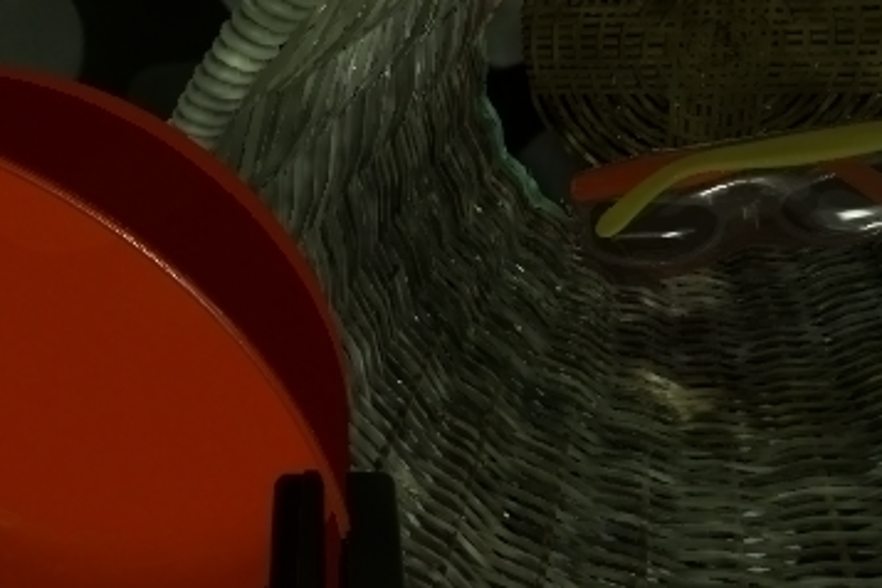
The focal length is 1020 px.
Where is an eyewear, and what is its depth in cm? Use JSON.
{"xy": [655, 211], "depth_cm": 41.1}
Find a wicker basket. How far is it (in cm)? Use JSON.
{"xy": [352, 147], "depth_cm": 28.9}
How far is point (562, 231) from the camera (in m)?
0.433
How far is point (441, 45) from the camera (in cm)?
34.9
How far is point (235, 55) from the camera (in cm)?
16.9
